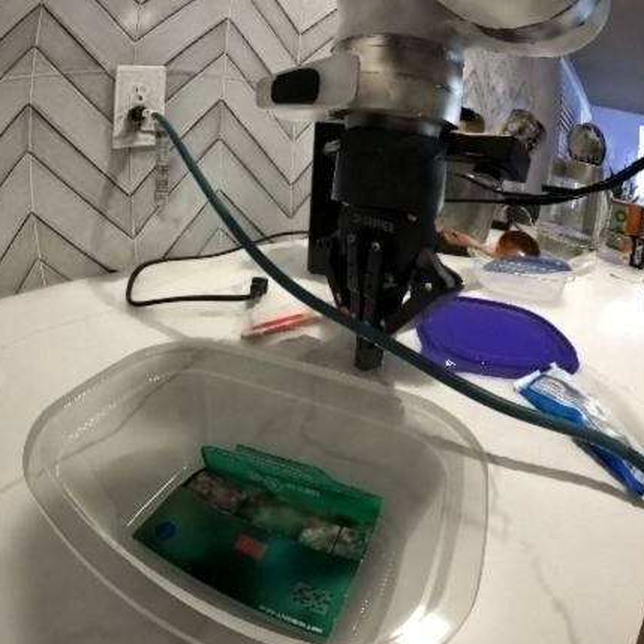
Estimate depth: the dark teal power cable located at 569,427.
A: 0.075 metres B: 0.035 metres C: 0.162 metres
C
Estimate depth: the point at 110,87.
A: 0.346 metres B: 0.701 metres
A
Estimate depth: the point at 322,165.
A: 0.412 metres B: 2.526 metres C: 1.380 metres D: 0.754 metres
A
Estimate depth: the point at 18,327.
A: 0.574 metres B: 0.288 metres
B
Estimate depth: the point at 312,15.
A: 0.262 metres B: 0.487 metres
B
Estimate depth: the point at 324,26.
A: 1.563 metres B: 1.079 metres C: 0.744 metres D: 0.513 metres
D
